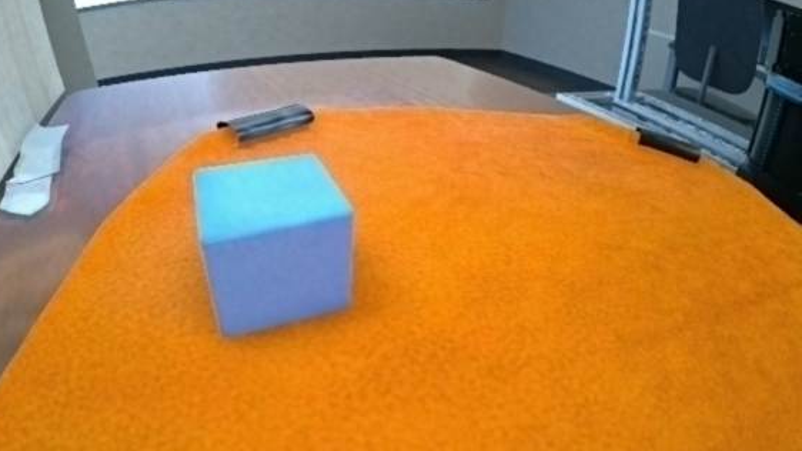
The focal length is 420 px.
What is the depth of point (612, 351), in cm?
7.7
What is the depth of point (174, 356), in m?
0.077
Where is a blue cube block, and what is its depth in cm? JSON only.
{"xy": [296, 204], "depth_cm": 8.1}
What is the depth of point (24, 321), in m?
0.081
